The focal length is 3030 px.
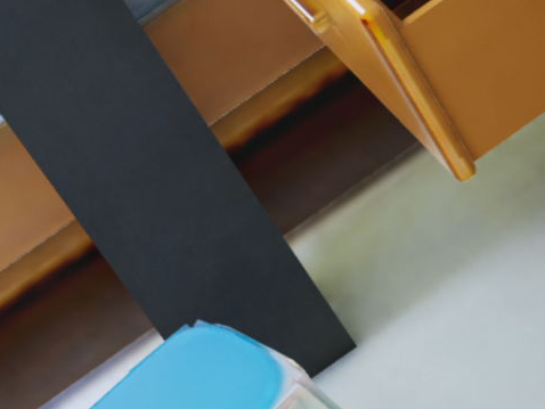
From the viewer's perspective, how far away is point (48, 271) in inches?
114.35

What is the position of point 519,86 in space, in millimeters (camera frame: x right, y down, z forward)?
(191, -92, 2348)

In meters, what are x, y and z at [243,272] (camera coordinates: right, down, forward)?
(-0.026, 0.061, 2.702)

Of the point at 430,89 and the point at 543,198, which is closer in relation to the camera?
the point at 430,89

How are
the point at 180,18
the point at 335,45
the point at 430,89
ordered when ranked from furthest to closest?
1. the point at 180,18
2. the point at 335,45
3. the point at 430,89

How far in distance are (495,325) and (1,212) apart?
0.477m

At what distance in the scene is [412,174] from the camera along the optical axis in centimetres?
294.3

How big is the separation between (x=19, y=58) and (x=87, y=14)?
0.222ft

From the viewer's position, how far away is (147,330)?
116.87 inches

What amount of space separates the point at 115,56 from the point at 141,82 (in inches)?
1.39

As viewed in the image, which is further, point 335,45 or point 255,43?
point 255,43

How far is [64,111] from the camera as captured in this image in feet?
8.464

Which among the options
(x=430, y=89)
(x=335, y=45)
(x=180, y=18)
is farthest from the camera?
(x=180, y=18)

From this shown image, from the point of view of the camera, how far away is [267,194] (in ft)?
9.672

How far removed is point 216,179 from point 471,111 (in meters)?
0.375

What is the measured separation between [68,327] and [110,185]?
1.141 feet

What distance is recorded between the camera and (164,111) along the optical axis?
8.564ft

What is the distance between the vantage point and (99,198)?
2.625m

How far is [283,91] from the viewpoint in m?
2.907

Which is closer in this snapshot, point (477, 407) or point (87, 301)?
point (477, 407)

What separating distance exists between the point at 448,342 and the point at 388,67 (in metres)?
0.466

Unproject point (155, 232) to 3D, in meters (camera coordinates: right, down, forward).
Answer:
(-0.102, 0.025, 2.657)

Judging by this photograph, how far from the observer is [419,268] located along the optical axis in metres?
2.820
